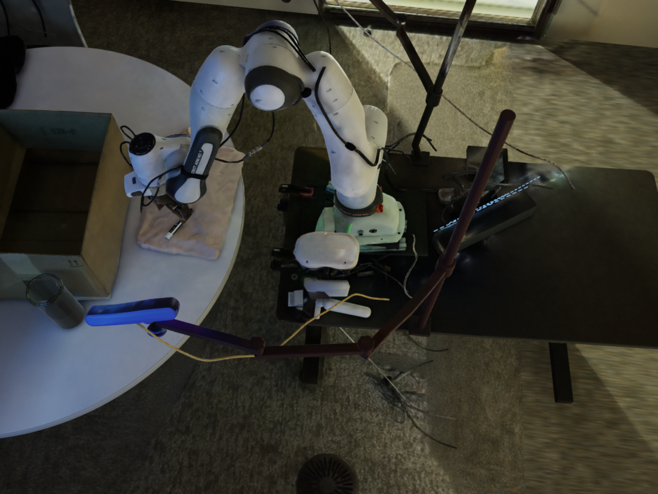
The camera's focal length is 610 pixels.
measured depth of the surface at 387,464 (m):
2.2
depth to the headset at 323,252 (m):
1.6
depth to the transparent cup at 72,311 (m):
1.7
